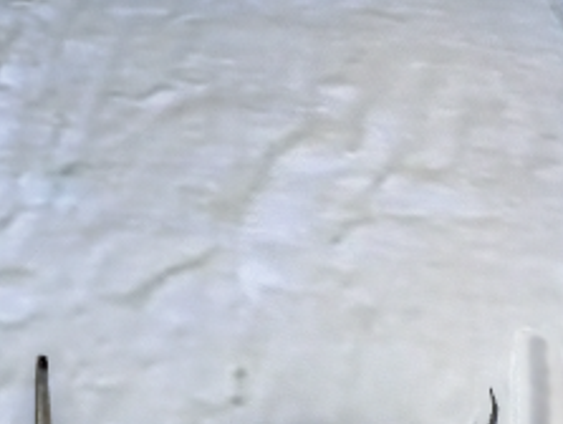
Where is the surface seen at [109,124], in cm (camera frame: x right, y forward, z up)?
(-7.4, 37.2, 3.7)

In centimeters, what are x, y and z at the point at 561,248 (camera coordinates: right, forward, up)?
(11.0, 31.1, -1.4)

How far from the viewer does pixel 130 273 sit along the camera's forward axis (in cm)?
32.2

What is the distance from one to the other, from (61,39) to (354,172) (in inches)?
6.32

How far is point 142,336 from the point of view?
0.305 m

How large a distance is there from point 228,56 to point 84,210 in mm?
103

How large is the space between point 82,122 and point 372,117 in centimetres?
12.7

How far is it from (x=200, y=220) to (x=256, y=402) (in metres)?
0.084

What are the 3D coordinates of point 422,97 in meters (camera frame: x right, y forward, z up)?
(0.064, 0.367, 0.051)

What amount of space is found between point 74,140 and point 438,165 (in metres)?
0.156

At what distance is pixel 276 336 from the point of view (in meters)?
0.299

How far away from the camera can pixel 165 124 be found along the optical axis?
36.8 centimetres

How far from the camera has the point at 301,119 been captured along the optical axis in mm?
363

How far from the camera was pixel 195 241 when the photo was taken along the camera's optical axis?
32.8 cm

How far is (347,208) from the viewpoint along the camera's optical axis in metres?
0.332

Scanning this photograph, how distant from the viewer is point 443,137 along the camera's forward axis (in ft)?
1.152

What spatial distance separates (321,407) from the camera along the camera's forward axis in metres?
0.280

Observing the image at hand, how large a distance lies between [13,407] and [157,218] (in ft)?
0.297
